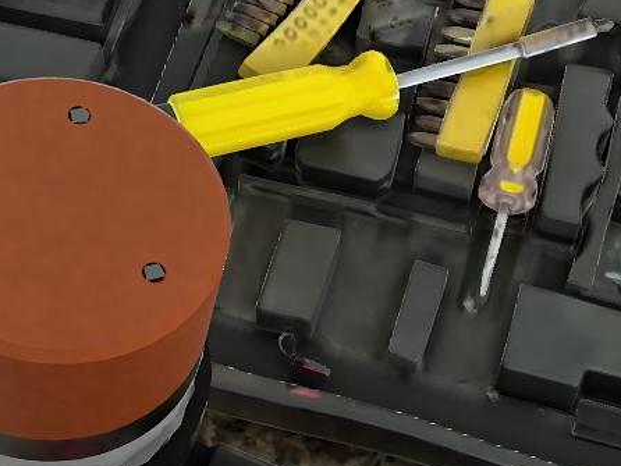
[INFO] spatial distance the stubby screwdriver at (522, 156) to the large yellow screwdriver at (339, 89): 78 mm.
[INFO] point (194, 463) compared to point (564, 335), nearer: Point (194, 463).
[INFO] point (209, 102) z-depth: 603 mm.
[INFO] lens-to-stubby screwdriver at (522, 156) distance: 618 mm.
[INFO] which nearer the large yellow screwdriver at (339, 89) or point (81, 205): Point (81, 205).
